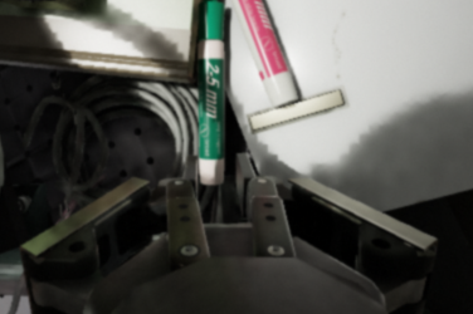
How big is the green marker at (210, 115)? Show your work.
Physical span ≈ 9.4 cm
Edge pixels: (210, 39), (210, 185)
Span in the image = 185 - 39 = 146 px
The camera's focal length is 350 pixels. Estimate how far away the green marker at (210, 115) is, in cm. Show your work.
Depth = focal length × physical span / span in the image = 350 × 9.4 / 146 = 22.5 cm
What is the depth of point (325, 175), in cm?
21.2
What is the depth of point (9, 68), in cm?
30.5
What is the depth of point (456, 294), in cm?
23.1
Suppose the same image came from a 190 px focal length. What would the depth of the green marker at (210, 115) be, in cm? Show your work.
Depth = focal length × physical span / span in the image = 190 × 9.4 / 146 = 12.2 cm
